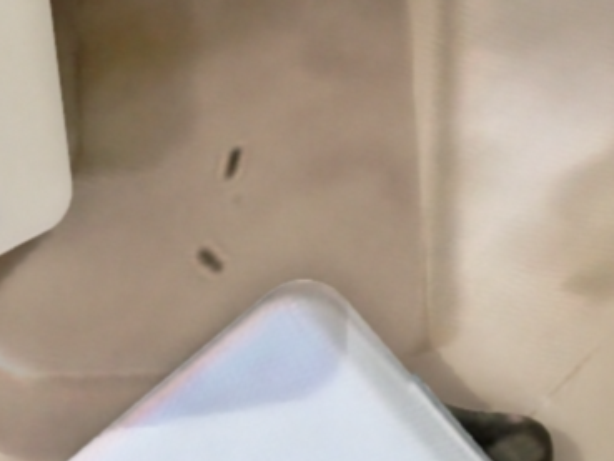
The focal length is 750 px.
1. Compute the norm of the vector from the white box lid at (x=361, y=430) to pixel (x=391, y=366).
Approximately 0.018 m
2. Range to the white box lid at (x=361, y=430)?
Approximately 0.192 m
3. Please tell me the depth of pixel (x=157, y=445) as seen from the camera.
Approximately 0.193 m
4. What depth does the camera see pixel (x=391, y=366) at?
Approximately 0.194 m
